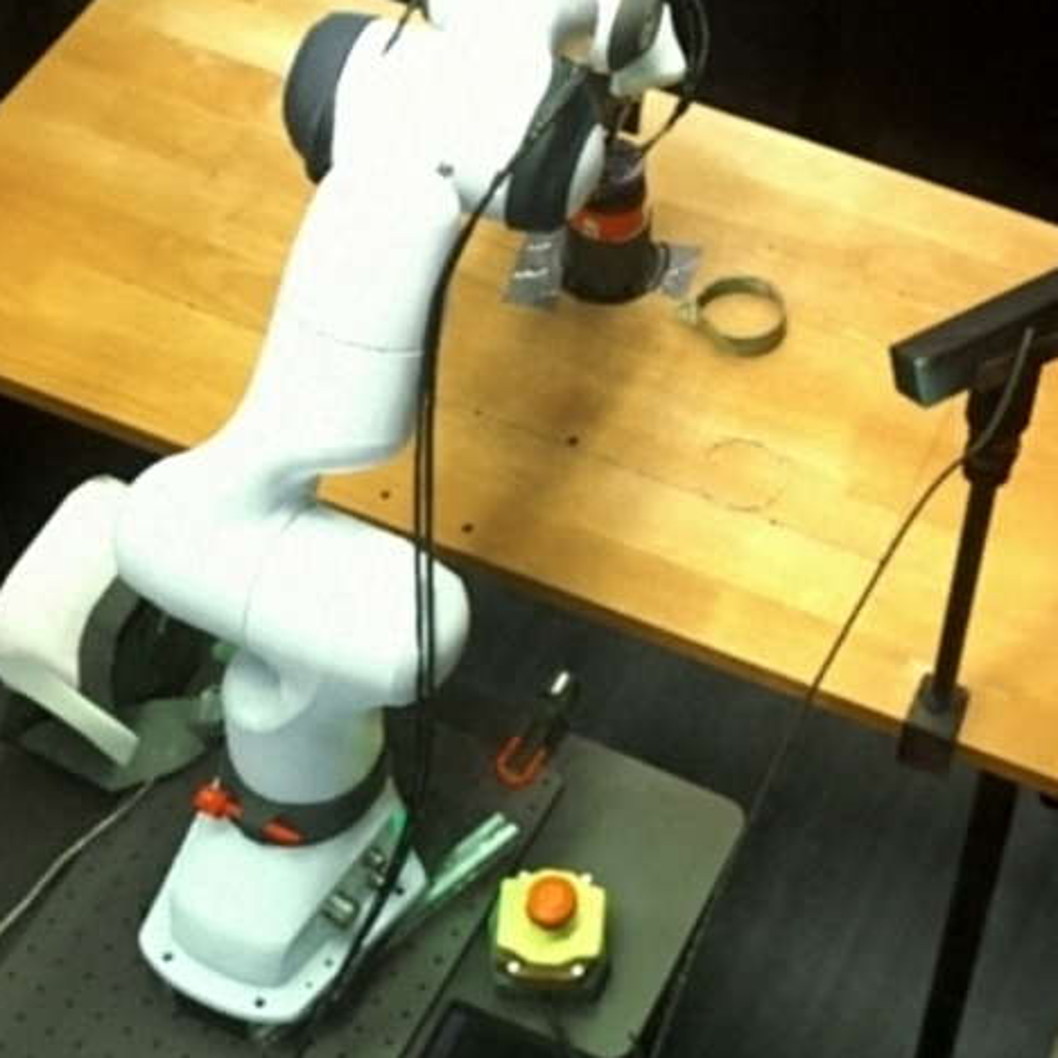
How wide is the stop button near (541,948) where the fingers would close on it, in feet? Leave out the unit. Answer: 0.3
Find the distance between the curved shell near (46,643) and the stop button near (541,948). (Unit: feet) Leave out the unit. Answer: 1.4
